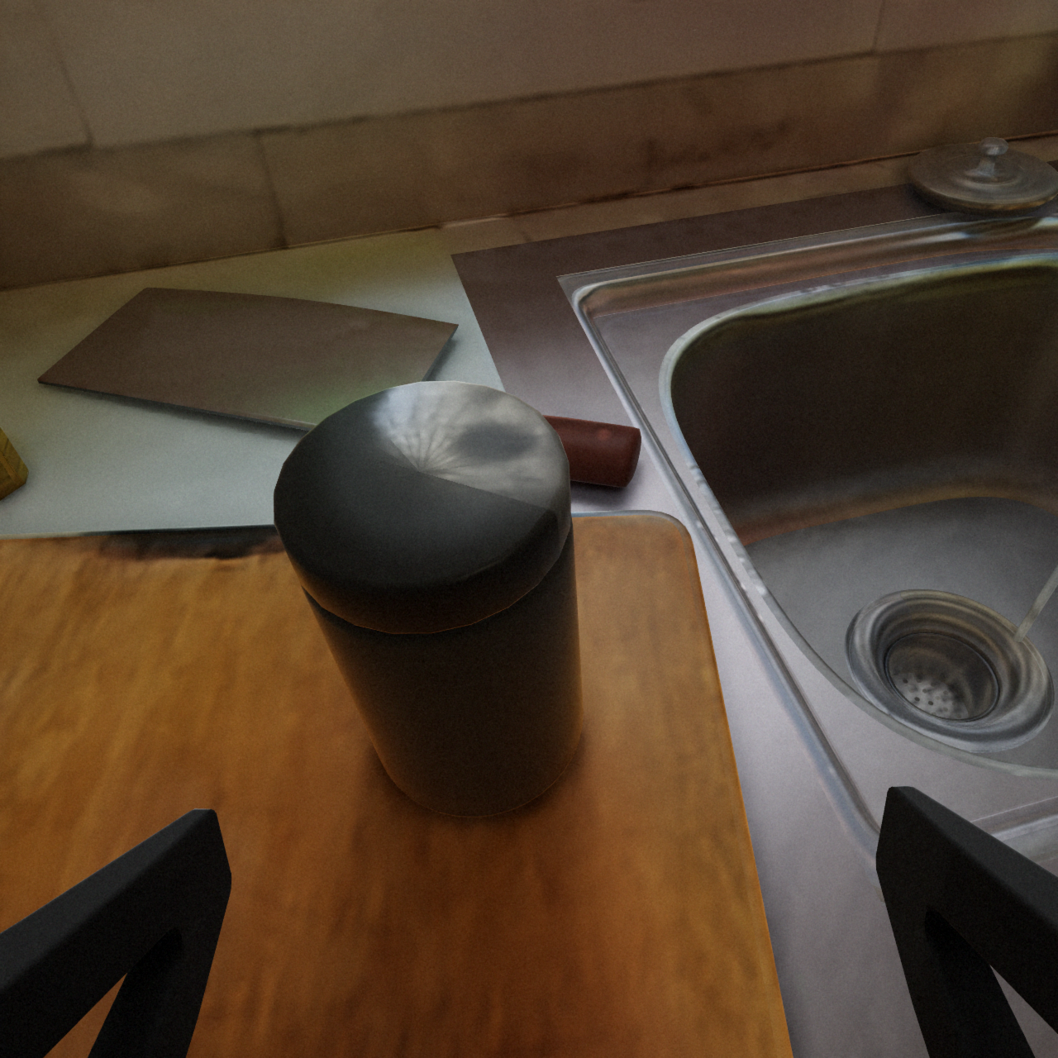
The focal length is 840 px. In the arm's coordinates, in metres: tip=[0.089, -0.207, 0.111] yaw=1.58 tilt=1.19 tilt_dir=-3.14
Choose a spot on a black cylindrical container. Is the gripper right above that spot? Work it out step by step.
Black cylindrical container: at (478, 531)
Spot straight below the gripper: (558, 1032)
Gap right in the image ≈ -0.012 m
Gap up in the image ≈ 0.059 m
Image right, in the arm's axes = (cos(yaw), sin(yaw)) = (cos(1.58), sin(1.58)) = (-0.009, 1.000)
Image up, in the arm's axes = (-sin(yaw), cos(yaw)) = (-1.000, -0.009)
Move = gap right × image right + gap up × image up = -0.012 × (-0.009, 1.000) + 0.059 × (-1.000, -0.009) = (-0.059, -0.013) m
Target = tip + move = (0.089, -0.207) + (-0.059, -0.013) = (0.030, -0.220) m
Length of the move = √((-0.059)² + (-0.013)²) = 0.060 m
Lined up (within 0.02 m)? 0.060 ≥ 0.02, so no
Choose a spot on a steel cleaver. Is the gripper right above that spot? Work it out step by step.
Steel cleaver: at (284, 375)
Spot straight below the gripper: (558, 1032)
Gap right in the image ≈ -0.129 m
Gap up in the image ≈ 0.282 m
Image right, in the arm's axes = (cos(yaw), sin(yaw)) = (cos(1.58), sin(1.58)) = (-0.009, 1.000)
Image up, in the arm's axes = (-sin(yaw), cos(yaw)) = (-1.000, -0.009)
Move = gap right × image right + gap up × image up = -0.129 × (-0.009, 1.000) + 0.282 × (-1.000, -0.009) = (-0.281, -0.132) m
Target = tip + move = (0.089, -0.207) + (-0.281, -0.132) = (-0.192, -0.339) m
Length of the move = √((-0.281)² + (-0.132)²) = 0.310 m
Lined up (within 0.02 m)? 0.310 ≥ 0.02, so no
